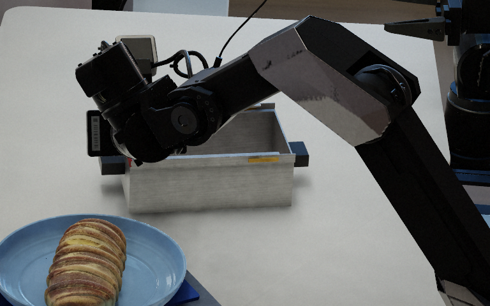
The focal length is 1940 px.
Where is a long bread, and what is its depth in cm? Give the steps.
Position in the image: (101, 242)
Edges: (53, 258), (123, 271)
Apparent size = sqrt((123 - 53)^2 + (271 - 258)^2) = 71 px
Actual size: about 7.0 cm
Depth = focal length * actual size / apparent size = 1940 * 7.0 / 71 = 191.3 cm
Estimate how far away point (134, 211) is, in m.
2.228
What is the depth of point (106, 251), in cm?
193.3
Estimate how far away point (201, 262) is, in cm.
214.3
